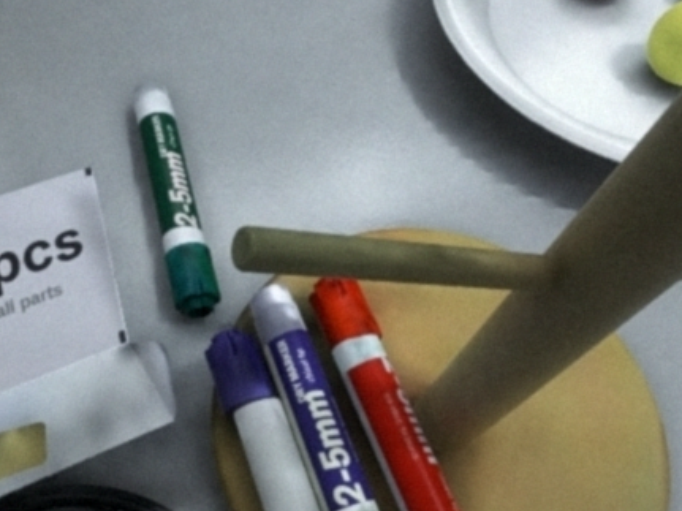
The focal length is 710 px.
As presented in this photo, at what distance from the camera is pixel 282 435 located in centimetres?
24.5

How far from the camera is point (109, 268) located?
25.5 centimetres

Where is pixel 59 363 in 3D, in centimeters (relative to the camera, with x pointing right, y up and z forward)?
(-9.9, -3.8, 23.3)

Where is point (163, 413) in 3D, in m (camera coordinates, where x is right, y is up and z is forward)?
(-0.062, -0.056, 0.239)

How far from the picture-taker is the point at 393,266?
0.144 m

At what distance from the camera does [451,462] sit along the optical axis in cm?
27.0

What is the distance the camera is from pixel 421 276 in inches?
5.89

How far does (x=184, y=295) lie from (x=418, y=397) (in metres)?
0.099

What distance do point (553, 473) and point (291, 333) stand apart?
0.106 metres

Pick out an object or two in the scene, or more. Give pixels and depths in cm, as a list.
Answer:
- white marker (287, 486): 23.6 cm
- white cardboard box (13, 309): 24.0 cm

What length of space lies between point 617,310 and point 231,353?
0.132 m

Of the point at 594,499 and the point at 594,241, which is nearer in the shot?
the point at 594,241

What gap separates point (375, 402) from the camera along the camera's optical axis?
10.12 inches

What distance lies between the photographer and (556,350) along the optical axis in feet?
0.621

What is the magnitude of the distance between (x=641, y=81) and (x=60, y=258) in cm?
29.6

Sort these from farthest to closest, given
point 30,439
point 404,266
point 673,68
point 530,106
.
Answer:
1. point 673,68
2. point 530,106
3. point 30,439
4. point 404,266

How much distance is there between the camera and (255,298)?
10.75 inches

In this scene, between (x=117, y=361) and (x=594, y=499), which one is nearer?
(x=117, y=361)
